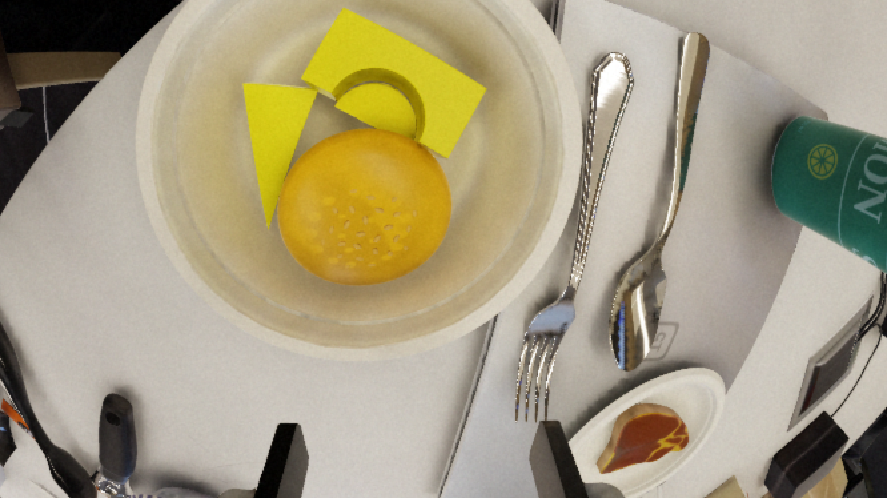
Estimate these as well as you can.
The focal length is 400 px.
farther from lens, the yellow arch block at (365, 48) or the silver fork at (610, 100): the silver fork
range to the green soda can at (821, 179): 0.126 m
gripper opening for the toy bun at (337, 200): 0.066 m
